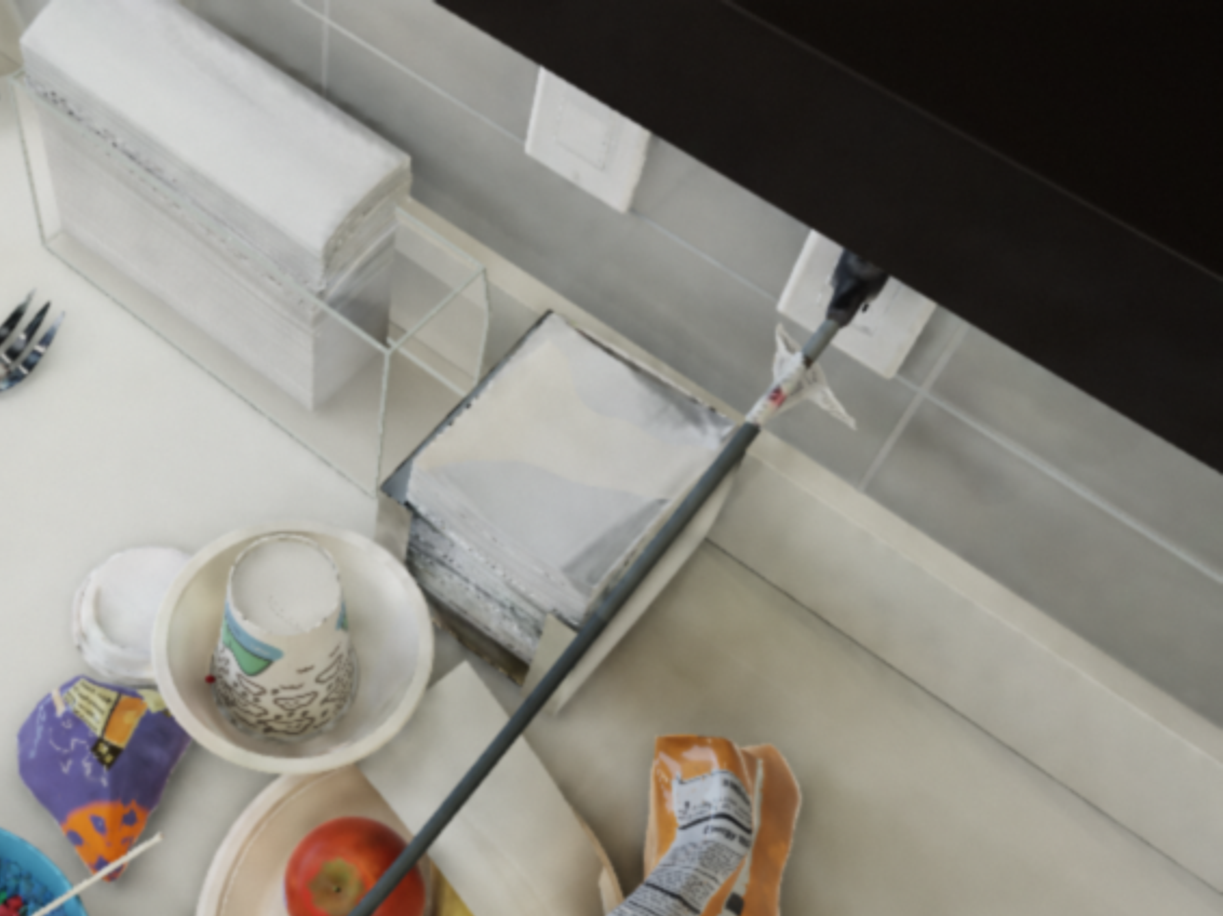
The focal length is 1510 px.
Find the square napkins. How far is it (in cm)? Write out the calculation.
Location: (599, 426)
Edges: (491, 380), (662, 515)
Apparent size = √((662 − 491)² + (515 − 380)²) = 218 px
True size ≈ 12.1 cm
Depth = focal length × true size ÷ apparent size = 1510 × 12.1 ÷ 218 = 83.8 cm
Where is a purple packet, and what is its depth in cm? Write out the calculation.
Location: (100, 735)
Edges: (54, 689), (149, 814)
Apparent size = √((149 − 54)² + (814 − 689)²) = 157 px
True size ≈ 8.8 cm
Depth = focal length × true size ÷ apparent size = 1510 × 8.8 ÷ 157 = 84.6 cm
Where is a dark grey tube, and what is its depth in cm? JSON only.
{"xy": [400, 871], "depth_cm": 69.4}
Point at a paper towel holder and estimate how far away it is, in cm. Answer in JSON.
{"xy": [444, 294], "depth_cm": 94.3}
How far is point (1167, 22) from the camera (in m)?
0.27
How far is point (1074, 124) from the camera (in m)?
0.26
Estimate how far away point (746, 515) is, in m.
0.91
